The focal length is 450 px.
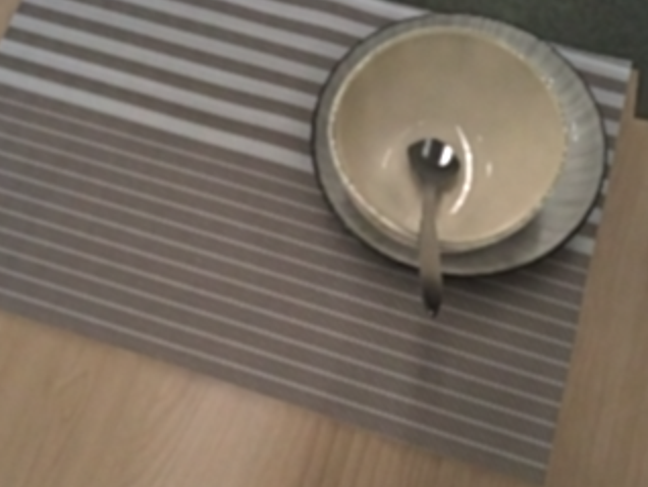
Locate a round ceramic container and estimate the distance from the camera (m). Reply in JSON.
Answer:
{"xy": [426, 92], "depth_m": 0.287}

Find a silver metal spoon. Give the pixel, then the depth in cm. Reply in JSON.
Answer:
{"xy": [443, 159], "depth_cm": 29.0}

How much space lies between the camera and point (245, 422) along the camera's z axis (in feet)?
0.863

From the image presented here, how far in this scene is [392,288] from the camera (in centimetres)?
28.8

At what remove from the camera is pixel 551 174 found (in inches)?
9.20

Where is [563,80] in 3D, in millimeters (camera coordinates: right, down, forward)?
(156, -100, 306)

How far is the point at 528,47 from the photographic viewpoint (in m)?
0.314

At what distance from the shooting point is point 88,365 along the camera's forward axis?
0.911 ft

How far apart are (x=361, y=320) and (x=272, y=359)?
0.062 metres

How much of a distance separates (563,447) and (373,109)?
0.233 m

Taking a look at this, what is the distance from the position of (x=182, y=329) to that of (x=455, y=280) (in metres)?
0.178

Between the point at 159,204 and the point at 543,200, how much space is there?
0.769ft

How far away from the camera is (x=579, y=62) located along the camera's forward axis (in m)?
0.342

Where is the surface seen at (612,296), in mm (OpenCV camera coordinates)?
(188, 38, 285)

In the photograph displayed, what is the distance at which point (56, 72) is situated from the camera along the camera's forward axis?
34.9 centimetres

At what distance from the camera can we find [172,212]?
30.9 cm
